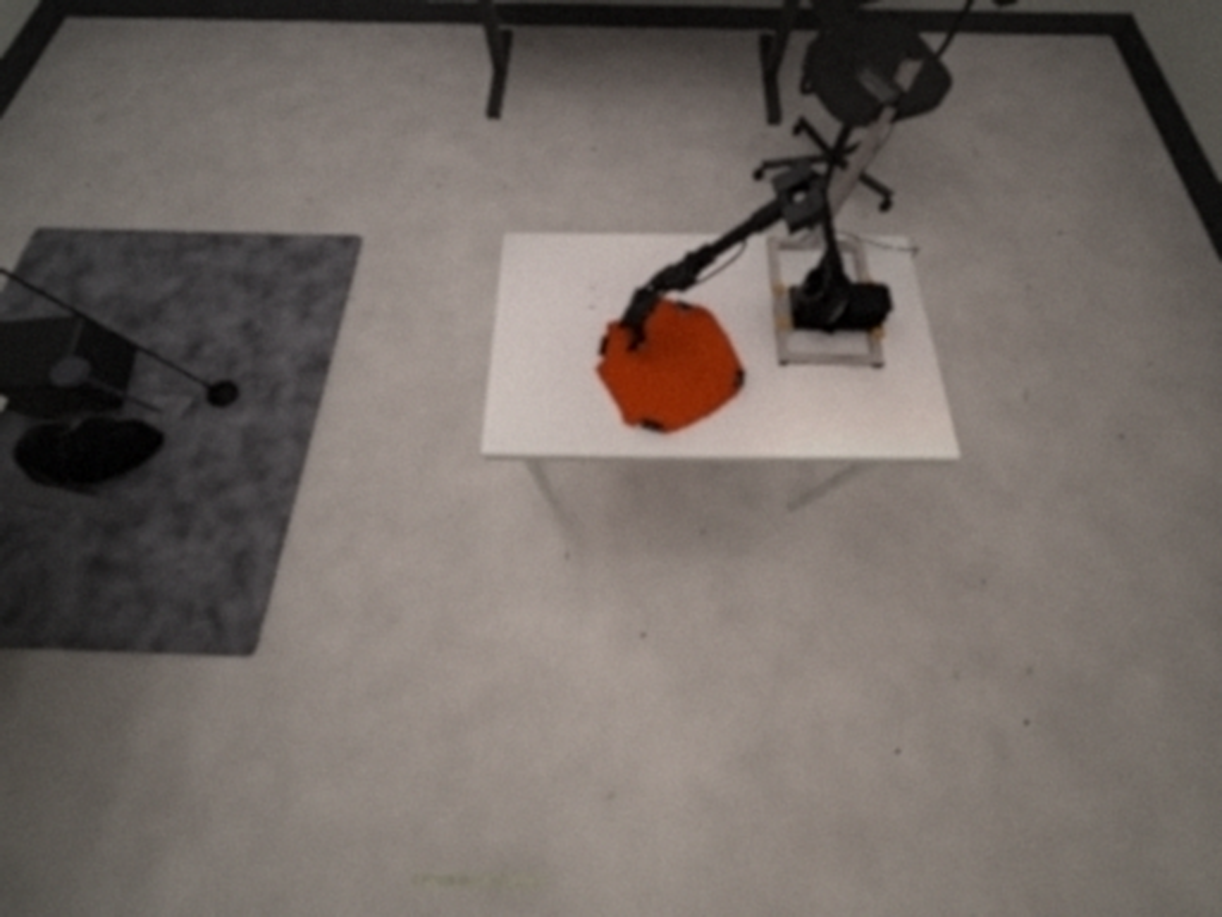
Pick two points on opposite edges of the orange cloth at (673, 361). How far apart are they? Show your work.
True span ≈ 30.5 cm
Edges: (609, 394), (727, 335)
Apparent span = √((727 − 609)² + (394 − 335)²) = 132 px
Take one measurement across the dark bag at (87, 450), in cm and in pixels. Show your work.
True span ≈ 24.1 cm
Edges: (85, 418), (91, 484)
Apparent span = √((91 − 85)² + (484 − 418)²) = 66 px
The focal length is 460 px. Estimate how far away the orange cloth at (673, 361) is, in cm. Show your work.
Depth = focal length × true span ÷ apparent span = 460 × 30.5 ÷ 132 = 106.3 cm
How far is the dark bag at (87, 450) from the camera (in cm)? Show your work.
Depth = focal length × true span ÷ apparent span = 460 × 24.1 ÷ 66 = 168.0 cm
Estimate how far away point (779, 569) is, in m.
1.583
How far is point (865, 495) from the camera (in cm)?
166.6
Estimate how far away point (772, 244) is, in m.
1.090
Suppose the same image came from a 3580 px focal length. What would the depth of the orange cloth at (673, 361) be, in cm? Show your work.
Depth = focal length × true span ÷ apparent span = 3580 × 30.5 ÷ 132 = 827.2 cm
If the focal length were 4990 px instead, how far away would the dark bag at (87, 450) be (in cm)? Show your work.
Depth = focal length × true span ÷ apparent span = 4990 × 24.1 ÷ 66 = 1822.1 cm
